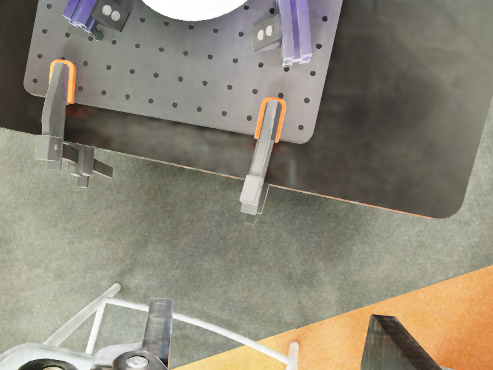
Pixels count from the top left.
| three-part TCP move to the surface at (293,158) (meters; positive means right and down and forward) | 0.08, 0.00, 0.34 |
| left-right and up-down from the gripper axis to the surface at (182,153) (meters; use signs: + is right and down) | -0.03, -0.01 |
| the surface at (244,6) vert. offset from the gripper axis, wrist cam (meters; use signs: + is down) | -0.14 |
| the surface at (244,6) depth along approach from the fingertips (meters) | 0.38 |
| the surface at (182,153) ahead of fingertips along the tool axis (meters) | 0.36 |
